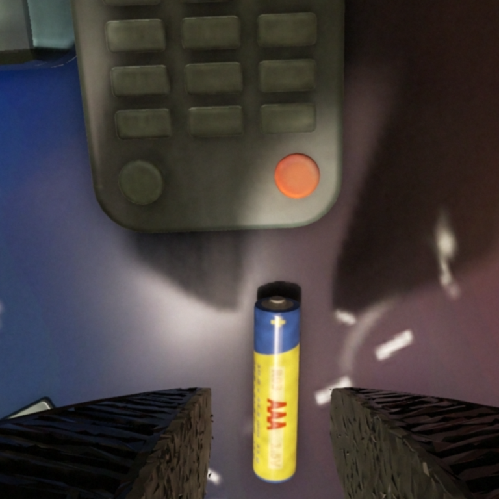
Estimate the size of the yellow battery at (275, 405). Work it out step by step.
Real size ≈ 4.5 cm
Opposite edges: (275, 483), (277, 295)
Apparent size = √((277 - 275)² + (483 - 295)²) = 188 px
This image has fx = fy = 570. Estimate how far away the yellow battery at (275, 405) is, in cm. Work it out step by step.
Depth = focal length · real size / apparent size = 570 · 4.5 / 188 = 13.6 cm
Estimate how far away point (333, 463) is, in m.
0.14
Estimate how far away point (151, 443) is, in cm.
6.1
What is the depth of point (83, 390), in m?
0.14
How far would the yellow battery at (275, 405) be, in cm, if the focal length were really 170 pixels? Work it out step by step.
Depth = focal length · real size / apparent size = 170 · 4.5 / 188 = 4.1 cm
